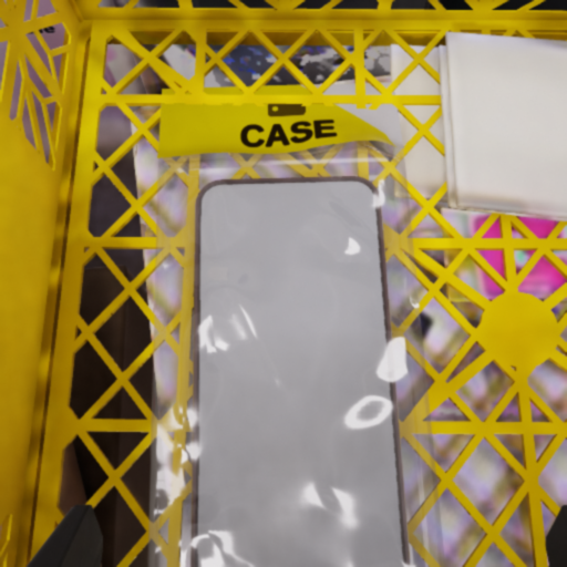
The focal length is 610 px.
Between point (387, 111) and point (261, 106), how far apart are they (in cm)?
5.4

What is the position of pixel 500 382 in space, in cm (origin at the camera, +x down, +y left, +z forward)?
(3.9, -8.5, 23.9)

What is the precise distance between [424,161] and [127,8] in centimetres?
14.7

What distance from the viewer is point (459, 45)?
0.262 metres

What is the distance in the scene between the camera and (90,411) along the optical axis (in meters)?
0.225

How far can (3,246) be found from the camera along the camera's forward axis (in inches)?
8.12

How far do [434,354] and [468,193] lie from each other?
0.066m

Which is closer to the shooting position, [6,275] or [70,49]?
[6,275]

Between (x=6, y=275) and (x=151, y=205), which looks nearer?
(x=6, y=275)

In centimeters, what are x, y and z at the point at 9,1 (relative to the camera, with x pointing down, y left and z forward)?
(-9.8, 9.5, 21.1)

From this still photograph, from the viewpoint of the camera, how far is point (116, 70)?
502 millimetres

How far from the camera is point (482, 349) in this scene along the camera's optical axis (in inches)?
9.17

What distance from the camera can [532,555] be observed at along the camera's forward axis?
22.1 centimetres

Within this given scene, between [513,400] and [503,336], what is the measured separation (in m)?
0.026

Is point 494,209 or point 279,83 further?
point 279,83

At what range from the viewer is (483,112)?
0.253 m

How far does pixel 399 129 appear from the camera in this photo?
10.10 inches

